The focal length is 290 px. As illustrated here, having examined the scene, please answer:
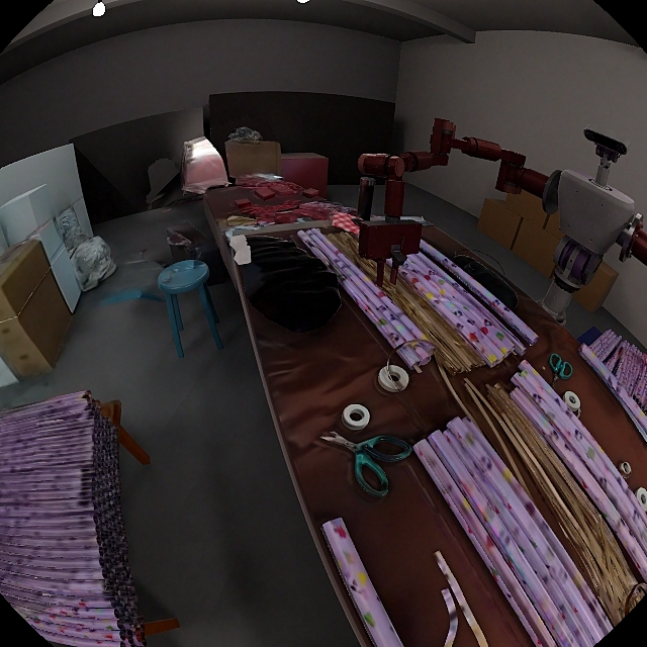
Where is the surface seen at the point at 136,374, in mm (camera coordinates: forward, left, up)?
(1442, 1094, -299)

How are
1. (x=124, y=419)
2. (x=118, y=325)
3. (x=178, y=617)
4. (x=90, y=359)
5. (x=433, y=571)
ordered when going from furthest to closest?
(x=118, y=325) → (x=90, y=359) → (x=124, y=419) → (x=178, y=617) → (x=433, y=571)

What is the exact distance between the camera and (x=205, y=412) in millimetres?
1316

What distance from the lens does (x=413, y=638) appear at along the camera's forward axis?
0.212 m

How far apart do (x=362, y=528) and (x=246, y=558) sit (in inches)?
32.60

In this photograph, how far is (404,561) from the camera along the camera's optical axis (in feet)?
1.016

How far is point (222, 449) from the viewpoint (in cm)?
117.9

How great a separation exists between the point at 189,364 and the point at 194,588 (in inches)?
46.53

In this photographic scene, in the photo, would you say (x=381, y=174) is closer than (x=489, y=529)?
No

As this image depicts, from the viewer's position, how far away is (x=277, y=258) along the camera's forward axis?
0.828 m

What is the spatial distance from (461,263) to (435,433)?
0.710 metres

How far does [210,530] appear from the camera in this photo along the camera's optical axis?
0.888 metres

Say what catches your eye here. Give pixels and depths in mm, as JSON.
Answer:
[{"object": "black bag", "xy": [292, 283], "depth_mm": 727}, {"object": "purple roll", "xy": [384, 300], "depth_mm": 745}]

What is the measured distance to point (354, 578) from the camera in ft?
0.896

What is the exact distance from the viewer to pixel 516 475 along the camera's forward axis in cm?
40.4

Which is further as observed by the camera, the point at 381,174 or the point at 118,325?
the point at 118,325

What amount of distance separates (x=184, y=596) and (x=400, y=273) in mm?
1423

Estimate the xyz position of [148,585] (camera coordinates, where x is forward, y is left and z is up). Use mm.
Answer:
(641, 679, -1015)
